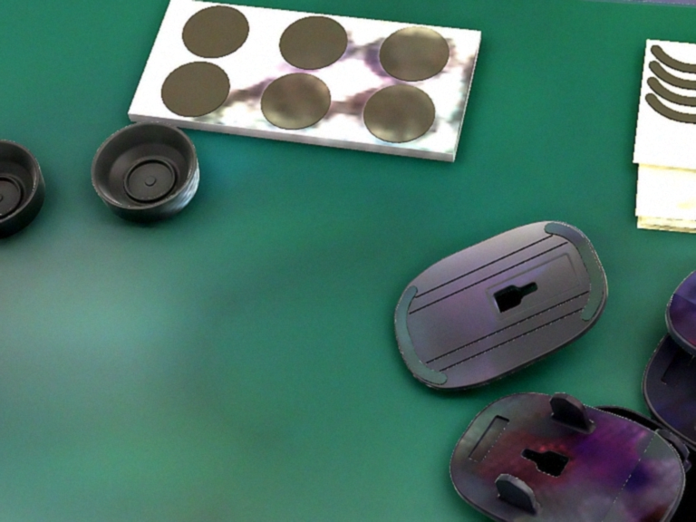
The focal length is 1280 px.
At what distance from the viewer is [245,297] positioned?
2.631 ft

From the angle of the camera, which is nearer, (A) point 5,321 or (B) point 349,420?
(B) point 349,420

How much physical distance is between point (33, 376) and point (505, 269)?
0.969 ft

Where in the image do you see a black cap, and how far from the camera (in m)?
(127, 179), 0.849 m

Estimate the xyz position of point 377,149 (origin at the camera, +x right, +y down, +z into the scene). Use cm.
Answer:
(1.9, -7.4, 84.4)

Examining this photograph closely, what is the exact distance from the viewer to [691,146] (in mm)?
815

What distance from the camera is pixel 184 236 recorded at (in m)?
0.83

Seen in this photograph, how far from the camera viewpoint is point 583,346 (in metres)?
0.76

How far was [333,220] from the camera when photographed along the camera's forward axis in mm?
825

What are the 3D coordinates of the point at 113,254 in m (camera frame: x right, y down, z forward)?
(-0.151, -0.004, 0.828)

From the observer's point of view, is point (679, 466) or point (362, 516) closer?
point (679, 466)

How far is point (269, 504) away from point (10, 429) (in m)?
0.17

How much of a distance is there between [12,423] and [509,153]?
0.36m

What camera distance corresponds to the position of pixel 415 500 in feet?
2.37

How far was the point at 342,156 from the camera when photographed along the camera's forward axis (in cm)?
85.0

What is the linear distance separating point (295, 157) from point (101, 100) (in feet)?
0.49

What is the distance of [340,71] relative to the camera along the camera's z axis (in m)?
0.88
